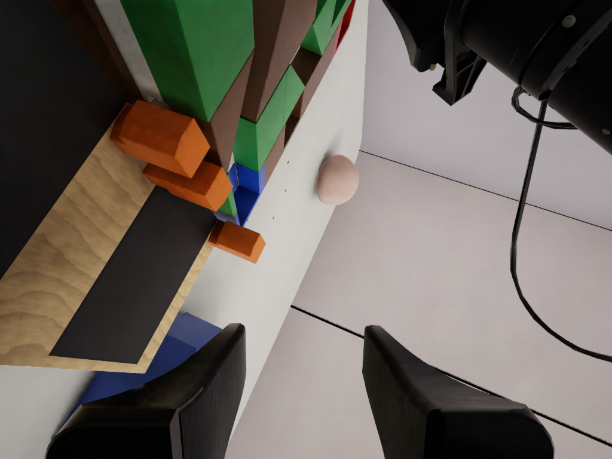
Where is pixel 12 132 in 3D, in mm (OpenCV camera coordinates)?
(-66, -22, 88)

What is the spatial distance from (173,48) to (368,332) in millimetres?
103

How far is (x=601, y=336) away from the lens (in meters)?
0.62

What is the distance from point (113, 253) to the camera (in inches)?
5.28

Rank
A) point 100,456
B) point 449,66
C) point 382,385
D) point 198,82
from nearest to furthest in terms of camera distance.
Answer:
point 100,456, point 198,82, point 382,385, point 449,66

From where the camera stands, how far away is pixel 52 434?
20.5 centimetres

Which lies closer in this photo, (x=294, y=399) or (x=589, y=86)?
(x=589, y=86)

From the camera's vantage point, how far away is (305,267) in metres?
0.66

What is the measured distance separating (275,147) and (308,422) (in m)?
0.53

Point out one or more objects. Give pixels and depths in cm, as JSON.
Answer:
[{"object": "ovoid", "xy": [336, 190], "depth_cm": 50.4}, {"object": "green angular block", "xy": [336, 15], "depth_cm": 22.2}]

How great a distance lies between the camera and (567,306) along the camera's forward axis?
641 millimetres

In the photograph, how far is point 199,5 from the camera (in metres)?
0.08

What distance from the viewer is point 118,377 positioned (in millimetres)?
218

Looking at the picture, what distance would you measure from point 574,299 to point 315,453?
485mm

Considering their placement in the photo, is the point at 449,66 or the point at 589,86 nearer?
the point at 589,86

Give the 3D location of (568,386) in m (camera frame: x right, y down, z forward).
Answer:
(0.401, 0.241, 0.598)

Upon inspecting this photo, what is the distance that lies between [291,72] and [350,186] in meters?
0.34

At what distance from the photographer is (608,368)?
0.60 m
